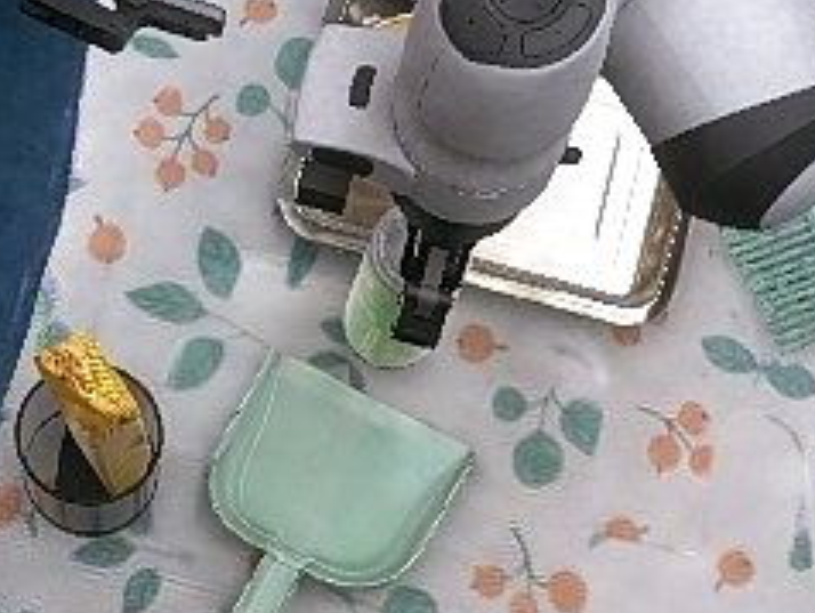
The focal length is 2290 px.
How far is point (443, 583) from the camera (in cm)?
138.8
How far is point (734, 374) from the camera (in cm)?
142.9
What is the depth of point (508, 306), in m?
1.425
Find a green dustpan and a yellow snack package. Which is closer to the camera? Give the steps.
Green dustpan: pixel (361, 470), depth ≈ 139.3 cm
Yellow snack package: pixel (66, 364), depth ≈ 122.3 cm
Depths: 122.3 < 139.3
Answer: yellow snack package
